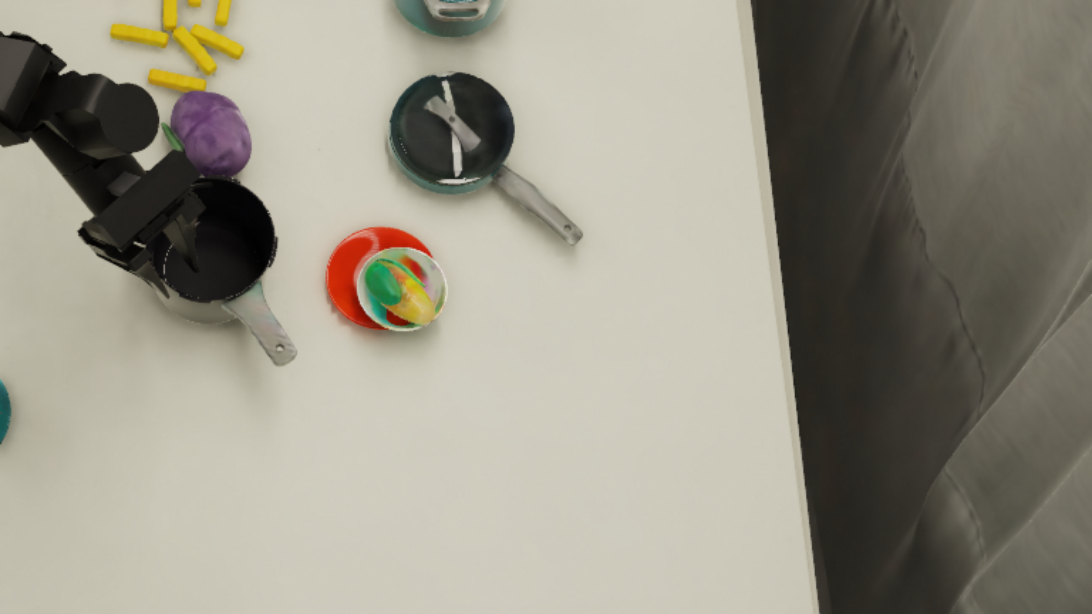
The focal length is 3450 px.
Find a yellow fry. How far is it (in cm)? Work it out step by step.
Position in the image: (208, 60)
Opposite edges: (176, 29), (213, 72)
Size in the image = sqrt((213 - 176)^2 + (72 - 29)^2) = 57 px
Real size ≈ 5.4 cm
Distance = focal length * real size / size in the image = 3450 * 5.4 / 57 = 326.8 cm
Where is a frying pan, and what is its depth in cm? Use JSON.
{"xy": [533, 199], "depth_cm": 310.4}
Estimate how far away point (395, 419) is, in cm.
304.2
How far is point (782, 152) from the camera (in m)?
3.961
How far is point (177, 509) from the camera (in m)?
2.990
